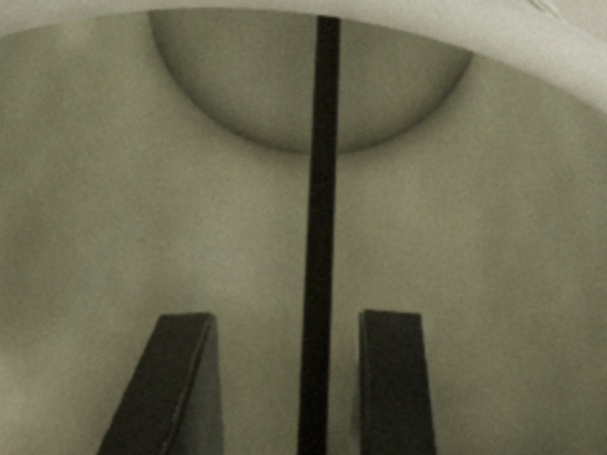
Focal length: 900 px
Q1. From the camera, how far is the spot at x=272, y=46 (cm)?
A1. approx. 15.9 cm

Q2. The spot at x=74, y=245: less than 6 cm from camera? Answer yes or no.
A2. no

Q3. For the spot at x=526, y=150 and the spot at x=433, y=124, which is farther from the camera?
A3. the spot at x=433, y=124

Q4. Say the depth of the spot at x=167, y=186. In cm, please.
A4. approx. 15.1 cm

Q5. Camera distance of the spot at x=283, y=334 (cm)?
A5. approx. 13.9 cm

Q6. What's the depth to the spot at x=203, y=247 (cm)?
A6. approx. 14.8 cm

